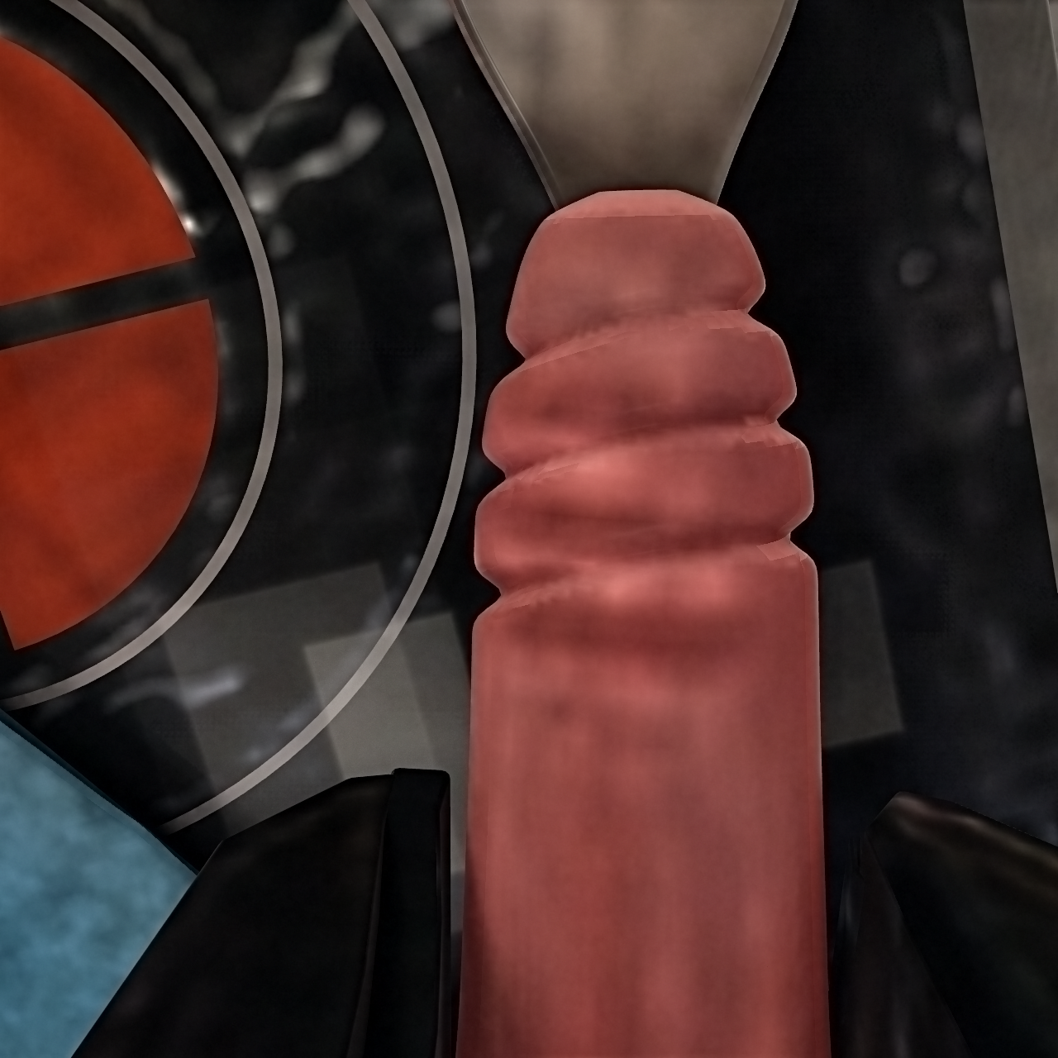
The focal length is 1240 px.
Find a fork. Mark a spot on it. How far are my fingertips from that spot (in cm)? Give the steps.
Where the fingertips would meet: at (636, 917), depth ≈ 7.6 cm
Fork: at (626, 484), depth ≈ 6.0 cm
Forward = object depth - fingertip depth = 6.0 - 7.6 = -1.6 cm
Right of the fingertips ≈ -0.2 cm
Down from the fingertips ≈ -2.6 cm
Distance = sqrt(forward^2 + right^2 + down^2) = sqrt((-1.6)^2 + (-0.2)^2 + (-2.6)^2) = 3.1 cm
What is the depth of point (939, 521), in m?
0.099
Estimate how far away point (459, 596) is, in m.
0.101
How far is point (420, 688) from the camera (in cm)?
10.2
